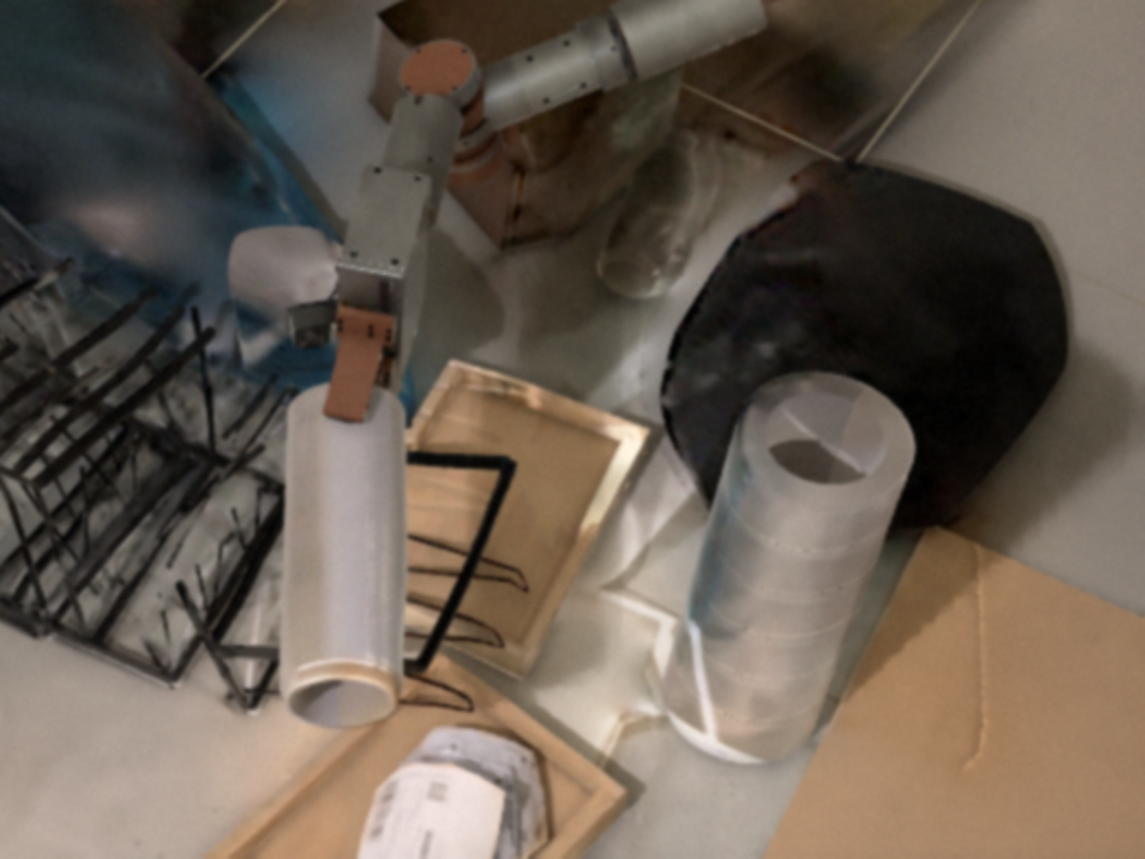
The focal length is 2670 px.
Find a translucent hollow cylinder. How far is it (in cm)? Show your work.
Pixel: (884, 448)
Edges: (732, 433), (902, 490)
Size in pixels = √((902 - 732)² + (490 - 433)²) = 179 px
Real size ≈ 11.4 cm
Distance = focal length · real size / size in pixels = 2670 · 11.4 / 179 = 170.0 cm
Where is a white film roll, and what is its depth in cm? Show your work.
Pixel: (354, 509)
Edges: (339, 727), (349, 423)
Size in pixels = √((349 - 339)² + (727 - 423)²) = 304 px
Real size ≈ 19.4 cm
Distance = focal length · real size / size in pixels = 2670 · 19.4 / 304 = 170.4 cm
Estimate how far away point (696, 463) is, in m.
2.065
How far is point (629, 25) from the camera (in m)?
1.874
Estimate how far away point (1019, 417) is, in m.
2.123
